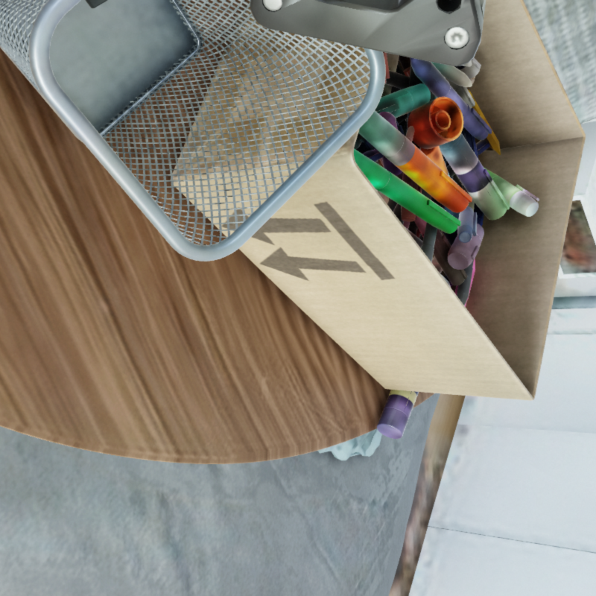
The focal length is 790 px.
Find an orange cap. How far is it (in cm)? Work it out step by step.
Pixel: (442, 124)
Edge pixels: (427, 102), (444, 143)
Size in pixels = sqrt((444 - 427)^2 + (143 - 102)^2) = 44 px
True size: about 2.5 cm
Depth = focal length * true size / size in pixels = 790 * 2.5 / 44 = 44.9 cm
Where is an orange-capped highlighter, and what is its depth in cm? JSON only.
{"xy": [418, 173], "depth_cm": 43.4}
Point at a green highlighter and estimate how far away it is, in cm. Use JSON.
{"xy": [385, 185], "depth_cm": 41.1}
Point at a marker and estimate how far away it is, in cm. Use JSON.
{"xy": [492, 209], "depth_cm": 52.9}
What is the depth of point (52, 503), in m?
0.893
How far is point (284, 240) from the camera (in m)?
0.401
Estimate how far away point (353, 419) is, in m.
0.509
